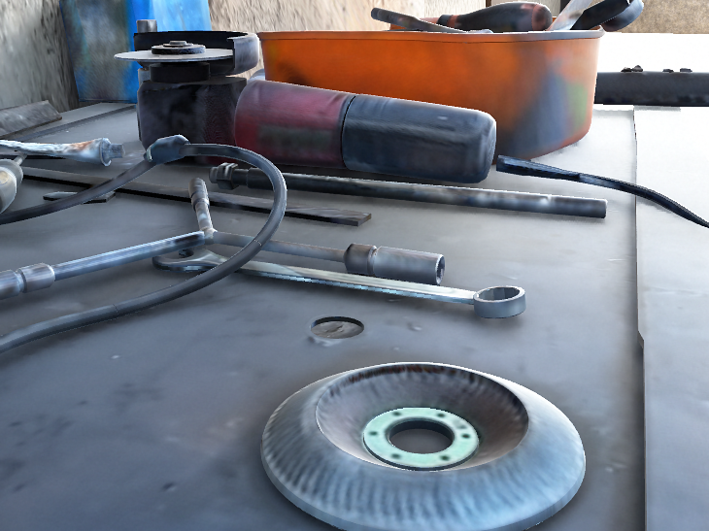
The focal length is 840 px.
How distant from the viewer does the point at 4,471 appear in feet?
0.890

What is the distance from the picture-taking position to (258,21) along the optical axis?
1.512 m

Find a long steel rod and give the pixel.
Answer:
(404, 191)

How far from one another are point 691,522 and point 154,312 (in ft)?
0.830

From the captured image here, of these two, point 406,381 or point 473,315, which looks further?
point 473,315

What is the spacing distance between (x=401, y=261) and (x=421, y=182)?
0.222m

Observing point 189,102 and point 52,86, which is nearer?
point 189,102

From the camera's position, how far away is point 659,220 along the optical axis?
1.689 ft

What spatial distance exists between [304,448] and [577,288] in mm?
213

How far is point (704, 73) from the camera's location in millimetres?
911

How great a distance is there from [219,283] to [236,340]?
0.071 m

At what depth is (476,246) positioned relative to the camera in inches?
19.40

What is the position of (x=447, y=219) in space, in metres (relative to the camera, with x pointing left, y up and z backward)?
(-0.060, 0.030, -0.543)

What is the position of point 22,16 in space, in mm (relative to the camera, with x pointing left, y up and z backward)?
(367, 276, -928)

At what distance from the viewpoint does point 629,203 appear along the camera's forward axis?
58.1cm

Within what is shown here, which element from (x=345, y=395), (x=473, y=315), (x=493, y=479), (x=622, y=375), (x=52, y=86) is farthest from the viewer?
(x=52, y=86)

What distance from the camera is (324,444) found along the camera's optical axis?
26.3 centimetres

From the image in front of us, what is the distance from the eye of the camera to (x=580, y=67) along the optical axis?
724 mm

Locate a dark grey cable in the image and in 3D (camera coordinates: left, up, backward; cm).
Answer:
(50, 328), at (13.1, -2.7, -36.0)
